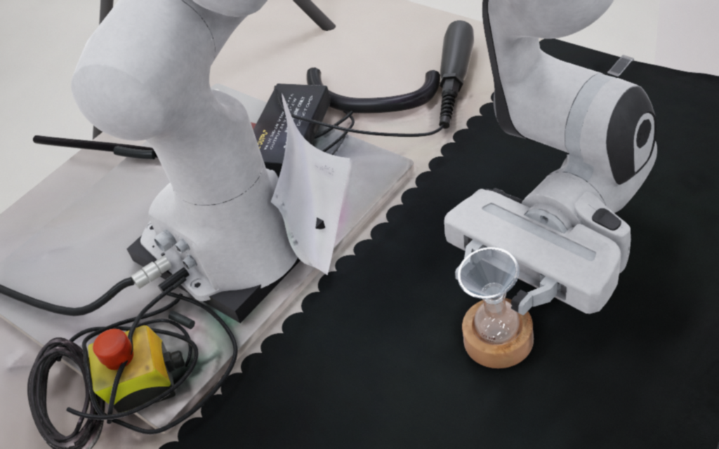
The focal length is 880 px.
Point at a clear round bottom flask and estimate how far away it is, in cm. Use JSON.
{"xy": [497, 327], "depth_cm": 97.1}
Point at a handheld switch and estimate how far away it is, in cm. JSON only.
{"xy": [456, 52], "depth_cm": 133.6}
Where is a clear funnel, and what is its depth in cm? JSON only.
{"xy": [485, 265], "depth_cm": 94.7}
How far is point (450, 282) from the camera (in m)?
1.092
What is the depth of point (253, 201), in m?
1.022
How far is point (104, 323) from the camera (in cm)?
112.2
